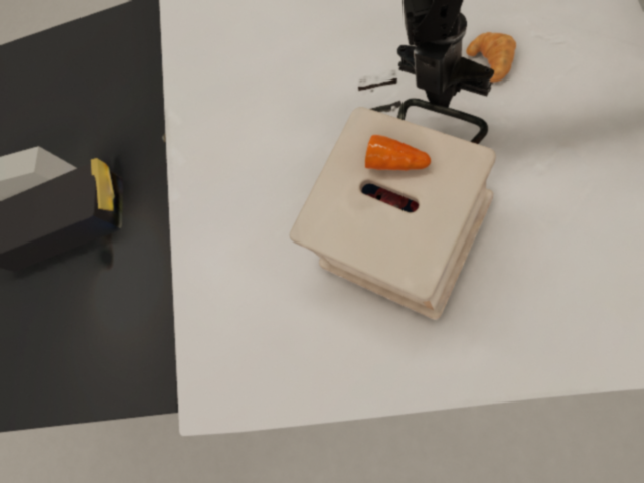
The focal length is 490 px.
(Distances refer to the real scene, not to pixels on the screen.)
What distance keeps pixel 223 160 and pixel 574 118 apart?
43.2cm

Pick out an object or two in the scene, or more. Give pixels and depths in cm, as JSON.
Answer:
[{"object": "orange brown toy croissant", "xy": [497, 51], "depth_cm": 56.9}, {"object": "wooden drawer box", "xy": [395, 252], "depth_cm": 44.3}]

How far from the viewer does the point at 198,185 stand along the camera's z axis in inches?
26.06

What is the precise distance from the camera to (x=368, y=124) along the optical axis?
489 millimetres

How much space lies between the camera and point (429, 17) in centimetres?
41.1

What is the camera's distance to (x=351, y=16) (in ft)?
2.20

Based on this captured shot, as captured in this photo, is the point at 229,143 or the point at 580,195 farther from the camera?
the point at 229,143

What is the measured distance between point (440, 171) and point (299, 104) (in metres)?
0.27

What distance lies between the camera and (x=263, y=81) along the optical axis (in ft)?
2.24

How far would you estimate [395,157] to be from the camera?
0.44 m

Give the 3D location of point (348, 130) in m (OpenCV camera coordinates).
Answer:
(0.027, -0.112, 0.493)

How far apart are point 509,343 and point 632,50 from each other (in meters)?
0.36

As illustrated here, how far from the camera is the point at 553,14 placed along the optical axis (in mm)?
587

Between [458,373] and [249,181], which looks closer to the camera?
[458,373]

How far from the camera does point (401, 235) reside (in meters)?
0.45

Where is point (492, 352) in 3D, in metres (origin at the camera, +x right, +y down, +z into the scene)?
(0.175, 0.114, 0.500)

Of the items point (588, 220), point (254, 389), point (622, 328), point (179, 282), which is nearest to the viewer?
point (622, 328)

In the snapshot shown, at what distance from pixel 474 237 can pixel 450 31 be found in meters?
0.21
